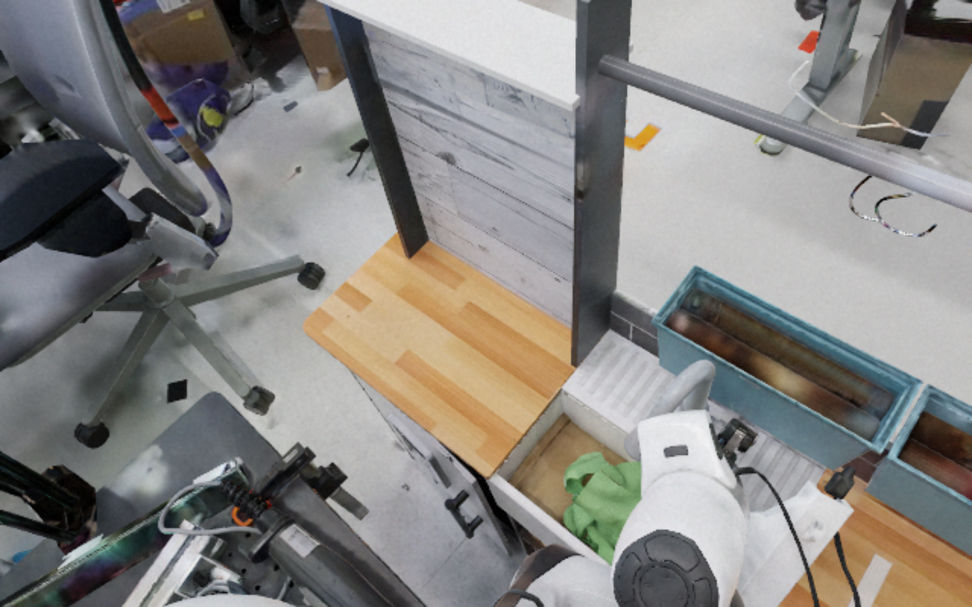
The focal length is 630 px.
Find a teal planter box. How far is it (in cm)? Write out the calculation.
Location: (754, 371)
Edge pixels: (751, 421), (803, 320)
Size in pixels = sqrt((803 - 751)**2 + (421 - 320)**2) = 114 px
Physical size ~ 13.9 cm
Distance from the camera = focal length * physical size / size in pixels = 630 * 13.9 / 114 = 76.8 cm
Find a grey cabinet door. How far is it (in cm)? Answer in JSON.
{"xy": [432, 463], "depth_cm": 99.1}
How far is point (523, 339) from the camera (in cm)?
93.7
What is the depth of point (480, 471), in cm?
84.0
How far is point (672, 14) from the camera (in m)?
2.238
